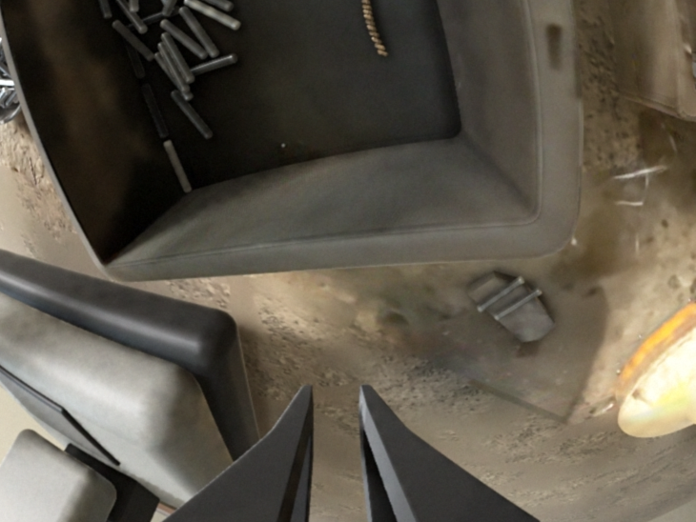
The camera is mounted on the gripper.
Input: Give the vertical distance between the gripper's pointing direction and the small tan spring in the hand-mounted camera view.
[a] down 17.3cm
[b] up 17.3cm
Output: [b]
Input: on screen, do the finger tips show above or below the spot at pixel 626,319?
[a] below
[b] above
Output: [a]
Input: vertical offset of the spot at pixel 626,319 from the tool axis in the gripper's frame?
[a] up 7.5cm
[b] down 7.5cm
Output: [b]
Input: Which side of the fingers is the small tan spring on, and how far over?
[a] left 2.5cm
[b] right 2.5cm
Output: [b]
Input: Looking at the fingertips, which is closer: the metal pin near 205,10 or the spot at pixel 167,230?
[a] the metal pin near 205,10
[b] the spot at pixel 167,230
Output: [b]
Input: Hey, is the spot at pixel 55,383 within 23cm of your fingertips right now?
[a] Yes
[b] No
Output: [b]
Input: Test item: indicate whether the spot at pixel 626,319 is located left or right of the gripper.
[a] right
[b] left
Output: [a]
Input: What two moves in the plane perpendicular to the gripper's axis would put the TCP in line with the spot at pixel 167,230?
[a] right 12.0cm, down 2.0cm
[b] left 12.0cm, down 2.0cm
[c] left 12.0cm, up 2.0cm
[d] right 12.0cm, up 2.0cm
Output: [c]
